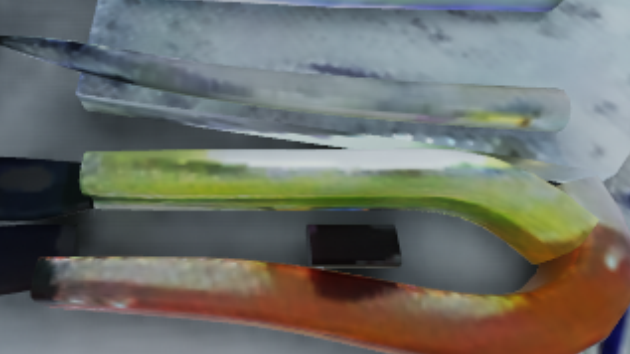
In this photo, does the point at <52, 48> lie less than 4 in from the point the shot was taken from? Return a boolean.
=> True
What distance separates the point at <215, 201> from the camera, in inches?
=> 2.4 in.
Let me check the distance from the point at <136, 86> to the point at <505, 148>. I need it in inches.
=> 2.1 in.
Tell me how far into the scene the point at <136, 86> sits, measured from the camera. I need it in inches.
=> 2.6 in.
Between the point at <501, 66> and the point at <118, 4>, what's the distance, in inches?
=> 2.5 in.
What distance is there between the point at <90, 136> and the point at <52, 48>, in inches?
=> 0.6 in.
Can you tell how far the point at <505, 148> is from the camera, in inches?
=> 2.8 in.
